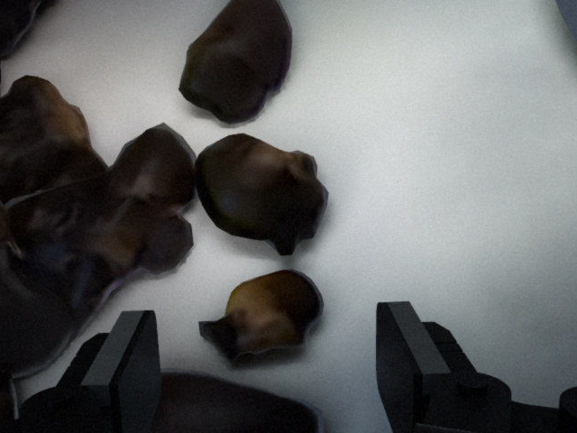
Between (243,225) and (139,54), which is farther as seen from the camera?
(139,54)

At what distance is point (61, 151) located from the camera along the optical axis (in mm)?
211

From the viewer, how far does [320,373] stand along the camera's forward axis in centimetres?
20.4

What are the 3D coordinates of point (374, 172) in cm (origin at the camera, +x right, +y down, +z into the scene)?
(2.9, -1.5, 22.8)

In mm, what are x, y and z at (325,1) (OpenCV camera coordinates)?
(14, -80, 253)

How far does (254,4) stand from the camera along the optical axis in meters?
0.24

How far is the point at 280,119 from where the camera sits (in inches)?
9.25

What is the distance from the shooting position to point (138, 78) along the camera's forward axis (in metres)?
0.24

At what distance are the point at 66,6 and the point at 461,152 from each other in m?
0.15

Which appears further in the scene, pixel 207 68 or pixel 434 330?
pixel 207 68

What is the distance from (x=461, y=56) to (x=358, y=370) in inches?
4.68

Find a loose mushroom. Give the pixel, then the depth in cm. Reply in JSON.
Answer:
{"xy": [279, 325], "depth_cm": 19.5}

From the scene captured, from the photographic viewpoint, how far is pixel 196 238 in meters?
0.22

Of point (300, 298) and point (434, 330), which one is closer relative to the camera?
point (434, 330)

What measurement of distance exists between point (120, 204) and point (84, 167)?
0.02 meters

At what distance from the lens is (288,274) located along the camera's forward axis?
208 mm

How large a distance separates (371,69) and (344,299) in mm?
85

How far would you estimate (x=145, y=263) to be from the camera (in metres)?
0.21
